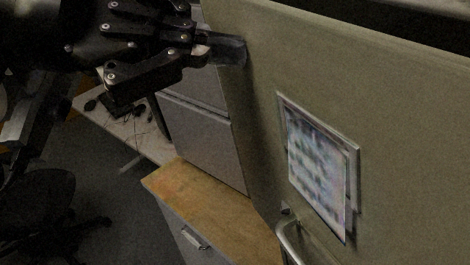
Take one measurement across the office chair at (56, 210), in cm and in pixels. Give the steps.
True size ≈ 55.7 cm
Opposite edges: (56, 168), (56, 256)
Apparent size = 256 − 168 = 88 px
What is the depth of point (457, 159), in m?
0.142
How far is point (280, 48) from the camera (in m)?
0.237
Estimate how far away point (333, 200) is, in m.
0.246
